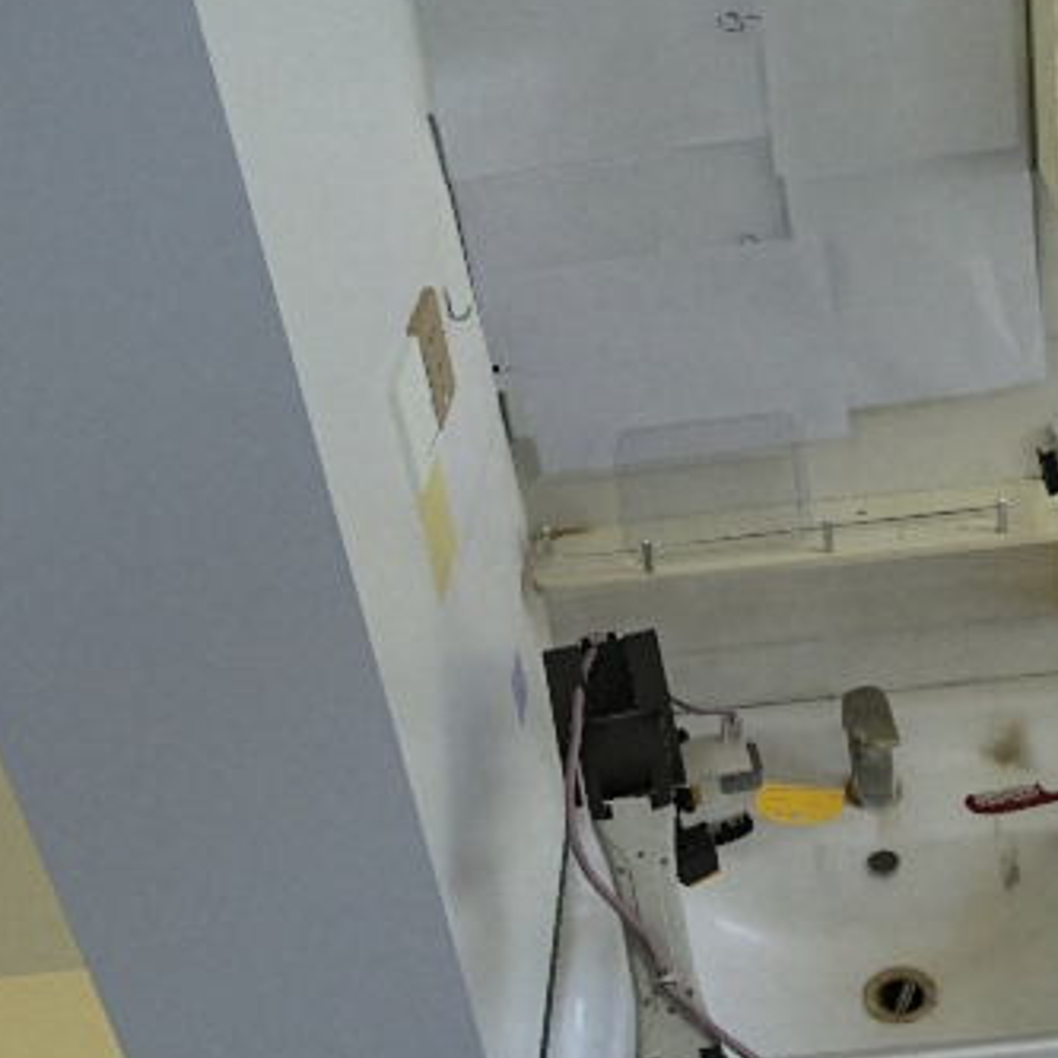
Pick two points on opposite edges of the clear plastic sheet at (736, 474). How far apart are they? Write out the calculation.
Actual span ≈ 17.6 cm
Edge pixels: (617, 488), (806, 467)
Apparent span = √((806 - 617)² + (488 - 467)²) = 190 px
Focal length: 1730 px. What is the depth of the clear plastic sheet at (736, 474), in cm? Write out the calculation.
Depth = focal length · actual span / apparent span = 1730 · 17.6 / 190 = 160.3 cm
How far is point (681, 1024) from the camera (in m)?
1.245
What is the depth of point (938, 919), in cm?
170.9
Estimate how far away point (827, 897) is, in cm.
171.3
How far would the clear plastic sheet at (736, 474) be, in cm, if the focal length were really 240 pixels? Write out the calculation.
Depth = focal length · actual span / apparent span = 240 · 17.6 / 190 = 22.2 cm
